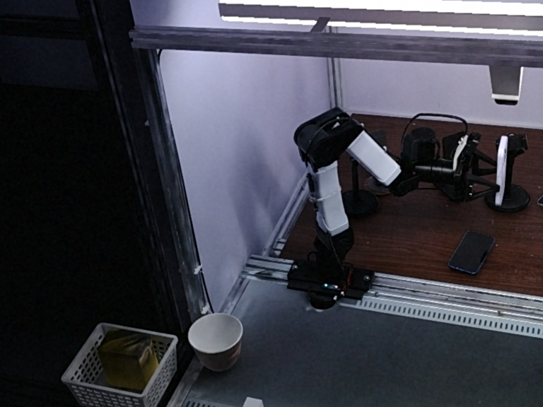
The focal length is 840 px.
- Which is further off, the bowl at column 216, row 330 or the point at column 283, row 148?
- The point at column 283, row 148
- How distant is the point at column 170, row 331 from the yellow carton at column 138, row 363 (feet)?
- 0.5 feet
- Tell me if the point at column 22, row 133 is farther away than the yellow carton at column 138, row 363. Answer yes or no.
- Yes
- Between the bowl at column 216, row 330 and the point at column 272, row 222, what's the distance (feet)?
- 1.6 feet
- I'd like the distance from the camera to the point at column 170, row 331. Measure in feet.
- 6.1 feet
